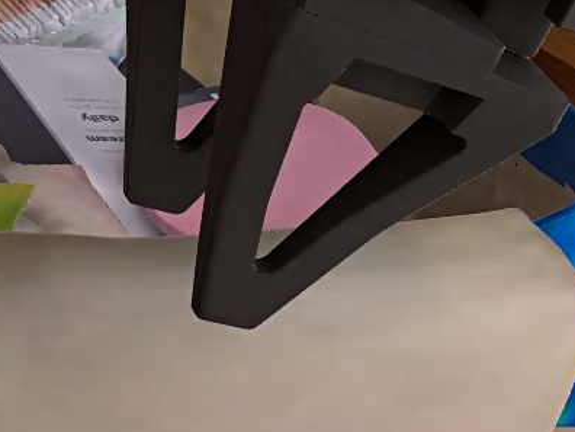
### how far away is pixel (151,194) from the camera in this shot
Use cm. Digits only.
43.6

### Which has the larger depth value, pixel (568,239) or pixel (344,201)?
pixel (568,239)

### What's the distance between pixel (151,194) and pixel (568,239) in cm? Digits only.
16.6

### Estimate depth: pixel (134,368). Use cm. Digits only.
45.6

### what is distance of pixel (320,271) to the camera
Use cm. Digits only.
40.2

### What's the distance to pixel (164,13) from the camera position in cm? Digits only.
41.5

### Give me the range from the camera to pixel (54,415). Use cm. Digits only.
44.6

### In three-dimensional space, how far apart are pixel (134,368) and pixel (320,271) in cm? Digits only.
7.2

